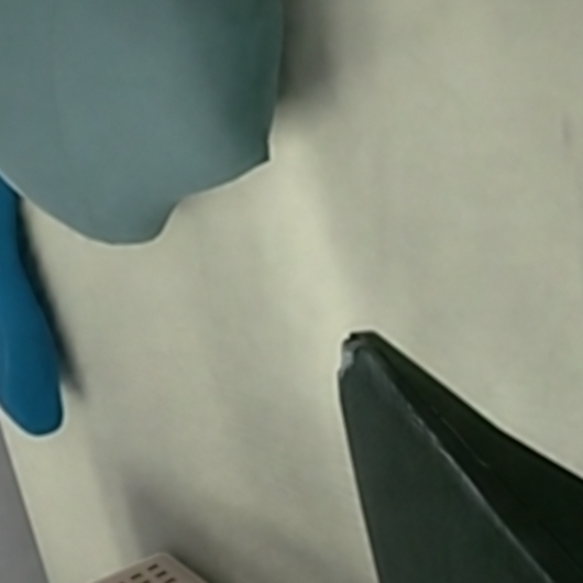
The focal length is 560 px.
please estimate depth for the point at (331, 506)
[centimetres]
~32.9 cm

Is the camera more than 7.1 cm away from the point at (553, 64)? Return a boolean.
true

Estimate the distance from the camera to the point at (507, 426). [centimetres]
~24.1 cm

